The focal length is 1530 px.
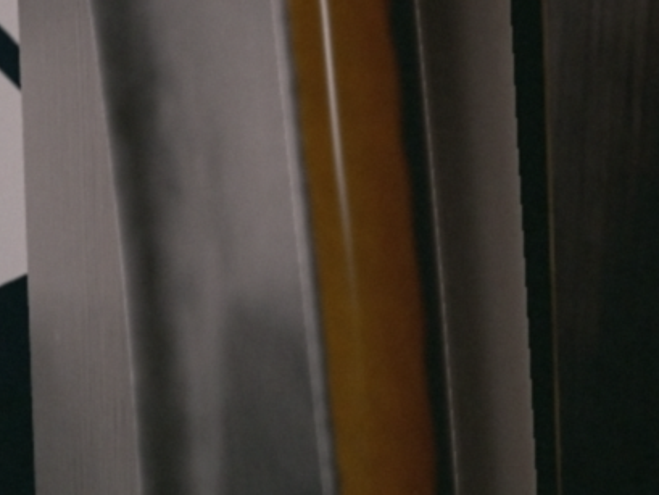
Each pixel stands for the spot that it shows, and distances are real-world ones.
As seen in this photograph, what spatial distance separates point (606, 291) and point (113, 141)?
98 millimetres

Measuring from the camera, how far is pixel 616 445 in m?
0.18

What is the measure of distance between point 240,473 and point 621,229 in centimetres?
6.8

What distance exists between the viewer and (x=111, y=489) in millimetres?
398

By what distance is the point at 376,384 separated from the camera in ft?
0.18

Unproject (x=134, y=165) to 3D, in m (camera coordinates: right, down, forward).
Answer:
(-0.031, -0.013, 0.245)

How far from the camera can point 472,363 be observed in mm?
59

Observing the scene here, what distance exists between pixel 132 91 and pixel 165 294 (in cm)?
3.2

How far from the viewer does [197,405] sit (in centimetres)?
24.1

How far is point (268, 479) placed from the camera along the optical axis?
0.18 metres

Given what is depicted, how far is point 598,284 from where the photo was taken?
0.596 feet

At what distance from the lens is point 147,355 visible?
25.4 cm

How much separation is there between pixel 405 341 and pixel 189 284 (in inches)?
7.19

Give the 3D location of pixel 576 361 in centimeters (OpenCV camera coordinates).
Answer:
(3.1, 1.4, 18.8)

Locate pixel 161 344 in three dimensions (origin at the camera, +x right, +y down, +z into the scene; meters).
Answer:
(-0.027, 0.016, 0.249)

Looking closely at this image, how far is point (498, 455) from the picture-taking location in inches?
2.47

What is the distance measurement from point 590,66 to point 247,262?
4.6 centimetres
